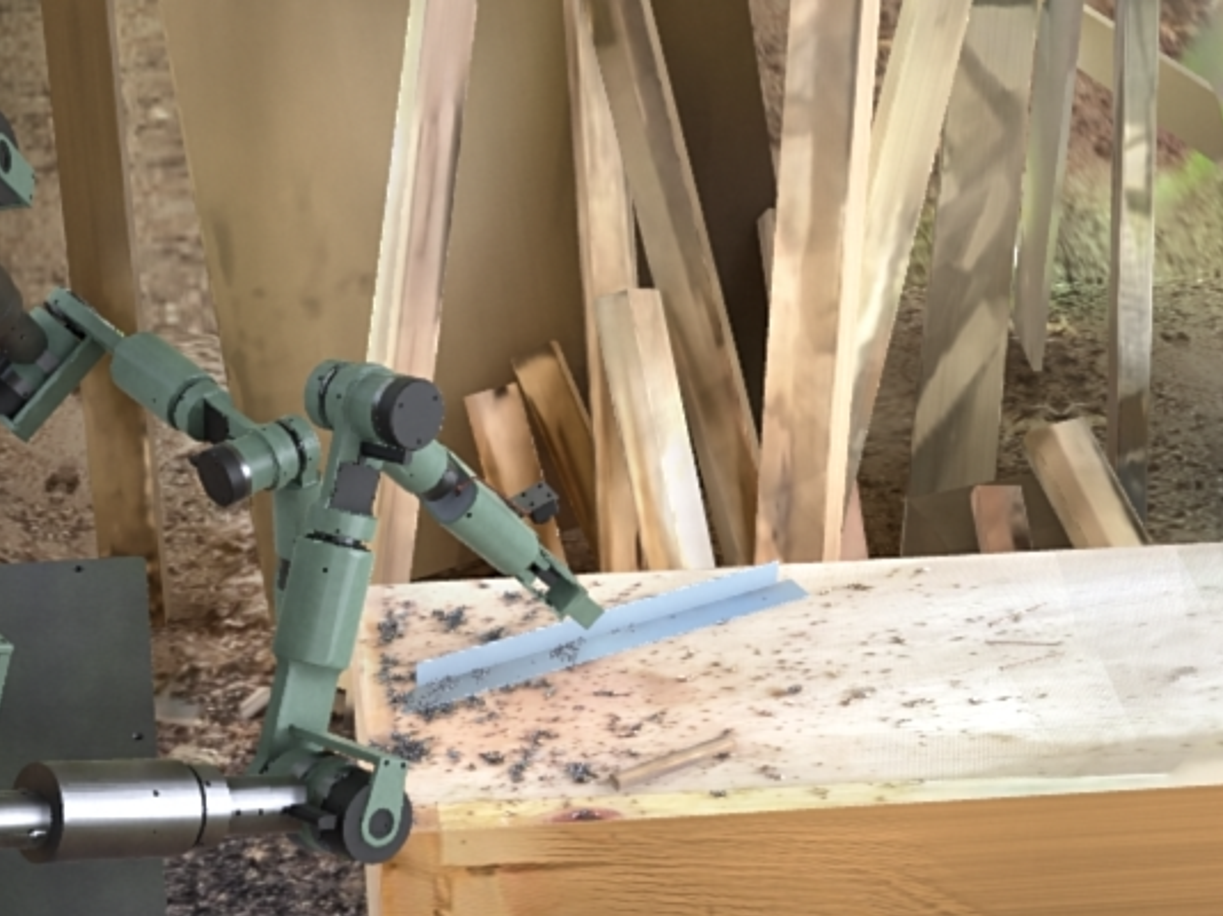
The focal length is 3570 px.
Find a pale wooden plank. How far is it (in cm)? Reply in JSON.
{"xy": [633, 342], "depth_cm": 365.7}
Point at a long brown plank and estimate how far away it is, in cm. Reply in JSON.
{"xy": [701, 367], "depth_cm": 371.9}
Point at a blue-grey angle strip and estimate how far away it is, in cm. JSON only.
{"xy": [708, 607], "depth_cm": 310.1}
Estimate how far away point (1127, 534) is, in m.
3.662
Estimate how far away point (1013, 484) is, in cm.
374.7
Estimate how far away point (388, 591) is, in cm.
311.2
